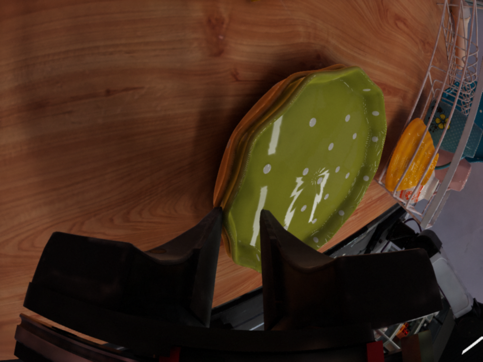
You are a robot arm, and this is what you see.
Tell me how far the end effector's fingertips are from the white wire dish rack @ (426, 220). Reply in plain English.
Distance from the fingertips to the white wire dish rack @ (426, 220): 24.9 centimeters.
